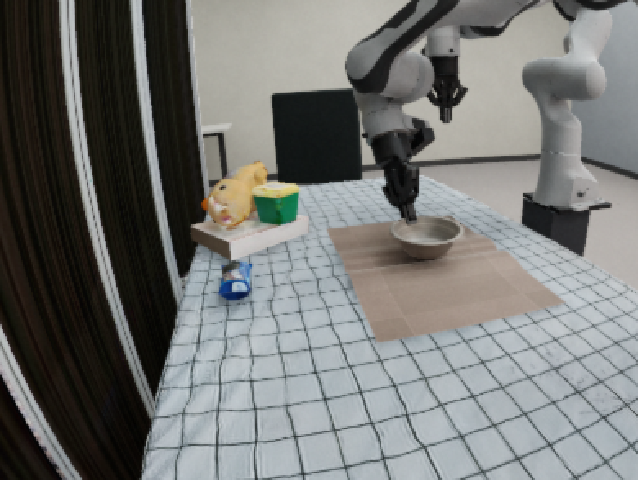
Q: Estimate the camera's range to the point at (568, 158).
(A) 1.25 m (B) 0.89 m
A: (B) 0.89 m
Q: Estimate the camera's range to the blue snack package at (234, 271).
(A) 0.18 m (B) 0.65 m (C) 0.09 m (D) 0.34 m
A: (B) 0.65 m
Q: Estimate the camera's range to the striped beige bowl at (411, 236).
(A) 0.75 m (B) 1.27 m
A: (A) 0.75 m
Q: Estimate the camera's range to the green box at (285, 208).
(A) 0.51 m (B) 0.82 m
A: (B) 0.82 m
